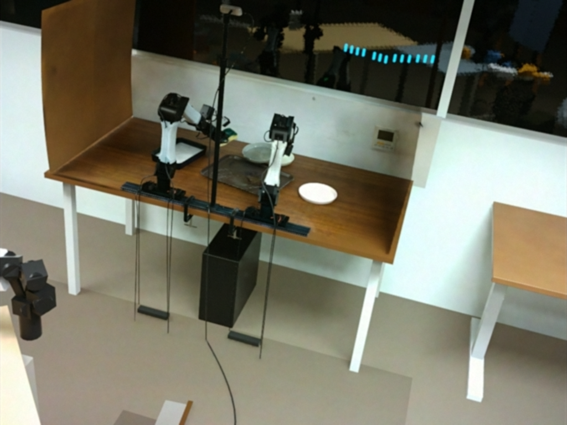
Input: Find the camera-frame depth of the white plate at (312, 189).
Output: 3.37m
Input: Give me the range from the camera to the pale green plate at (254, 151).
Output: 3.50m
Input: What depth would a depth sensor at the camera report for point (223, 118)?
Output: 3.34m
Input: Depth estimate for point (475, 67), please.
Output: 3.27m
